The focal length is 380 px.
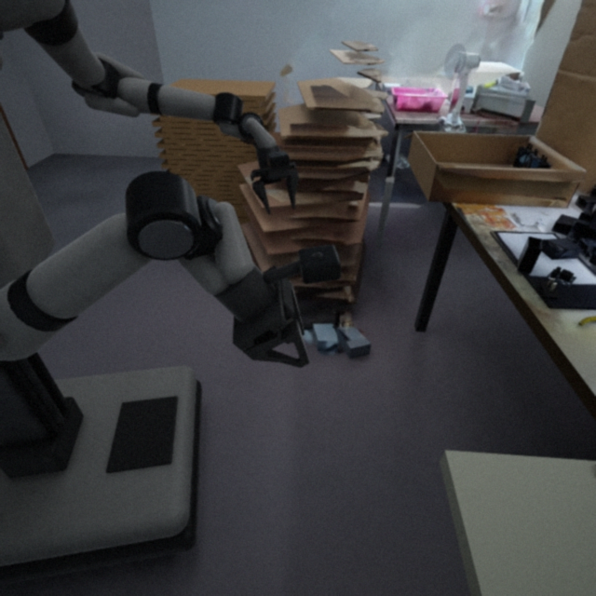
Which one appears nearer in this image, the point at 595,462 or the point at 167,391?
the point at 595,462

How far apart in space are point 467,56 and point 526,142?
592 millimetres

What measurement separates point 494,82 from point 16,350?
2.04m

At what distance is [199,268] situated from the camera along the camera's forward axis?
39.7 centimetres

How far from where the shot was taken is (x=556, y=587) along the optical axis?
31.8 cm

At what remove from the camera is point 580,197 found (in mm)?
922

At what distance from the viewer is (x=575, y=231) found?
767 mm

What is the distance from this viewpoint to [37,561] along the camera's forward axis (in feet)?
2.69

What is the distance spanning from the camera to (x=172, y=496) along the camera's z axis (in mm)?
850

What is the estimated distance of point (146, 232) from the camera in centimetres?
31.9

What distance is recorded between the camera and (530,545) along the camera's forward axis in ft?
1.12

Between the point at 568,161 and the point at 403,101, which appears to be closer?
the point at 568,161

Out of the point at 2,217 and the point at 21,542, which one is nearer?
the point at 2,217

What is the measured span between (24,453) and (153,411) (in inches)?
11.15

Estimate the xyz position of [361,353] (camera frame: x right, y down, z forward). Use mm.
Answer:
(247, 214, 1460)

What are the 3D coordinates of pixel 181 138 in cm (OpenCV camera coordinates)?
(-49.6, -67.8, 160.5)

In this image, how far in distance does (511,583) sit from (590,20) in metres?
1.16
